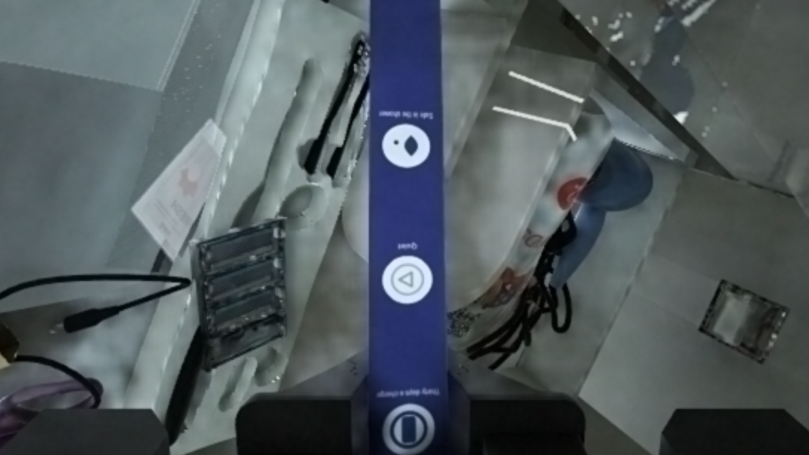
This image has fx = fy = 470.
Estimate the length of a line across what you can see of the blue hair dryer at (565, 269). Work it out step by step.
Physical size ≈ 28.8 cm
Endpoints: (497, 367), (643, 159)
Size in the image = √((643 − 497)² + (367 − 159)²) = 254 px
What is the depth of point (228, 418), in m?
0.289
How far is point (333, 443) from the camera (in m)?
0.117
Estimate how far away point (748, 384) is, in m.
1.174
